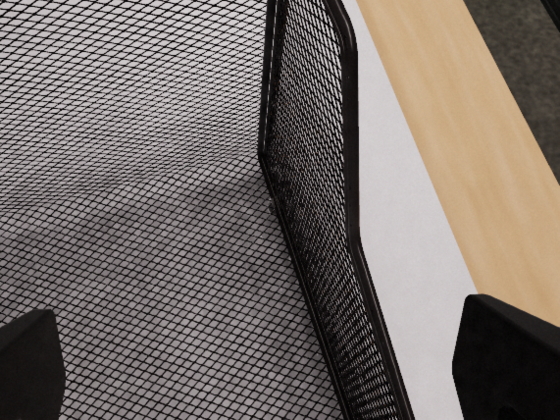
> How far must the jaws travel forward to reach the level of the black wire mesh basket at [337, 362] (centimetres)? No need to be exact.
12
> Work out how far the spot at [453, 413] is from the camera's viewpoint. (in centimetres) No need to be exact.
25
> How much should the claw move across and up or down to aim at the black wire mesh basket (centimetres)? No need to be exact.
right by 4, then down by 12
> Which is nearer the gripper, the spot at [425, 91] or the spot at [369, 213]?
spot at [369, 213]
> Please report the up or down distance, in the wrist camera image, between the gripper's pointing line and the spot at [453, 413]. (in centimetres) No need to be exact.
down by 14
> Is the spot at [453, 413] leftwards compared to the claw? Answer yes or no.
No
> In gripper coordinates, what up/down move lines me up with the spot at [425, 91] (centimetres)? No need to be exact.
down by 4
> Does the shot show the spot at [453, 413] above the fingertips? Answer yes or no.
No
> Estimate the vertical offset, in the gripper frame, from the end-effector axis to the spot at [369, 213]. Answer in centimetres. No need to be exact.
down by 8
